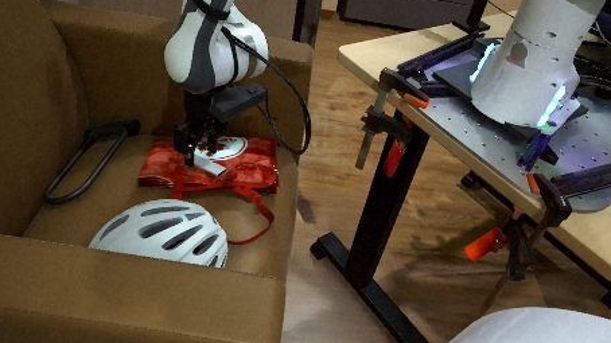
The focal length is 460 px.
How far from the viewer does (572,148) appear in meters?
0.816

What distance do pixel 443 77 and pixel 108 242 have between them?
661 millimetres

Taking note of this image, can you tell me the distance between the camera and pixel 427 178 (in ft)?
6.077

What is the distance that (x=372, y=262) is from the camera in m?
1.233

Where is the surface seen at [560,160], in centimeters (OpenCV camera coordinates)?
(43.5, -1.8, 78.4)

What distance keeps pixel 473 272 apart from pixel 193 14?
1.252 metres

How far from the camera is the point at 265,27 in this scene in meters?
1.522

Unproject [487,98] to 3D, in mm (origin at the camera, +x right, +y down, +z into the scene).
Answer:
(317, -126, 800)

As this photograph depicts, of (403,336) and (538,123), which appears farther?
(403,336)

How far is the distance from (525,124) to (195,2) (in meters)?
0.568

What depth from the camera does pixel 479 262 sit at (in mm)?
1561

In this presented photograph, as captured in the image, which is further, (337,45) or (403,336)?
(337,45)

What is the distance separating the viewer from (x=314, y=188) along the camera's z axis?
1716mm

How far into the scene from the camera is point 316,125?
2010 mm

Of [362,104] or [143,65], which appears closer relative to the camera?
[143,65]

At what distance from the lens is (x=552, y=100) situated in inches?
29.77

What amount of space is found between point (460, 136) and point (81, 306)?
2.053 ft
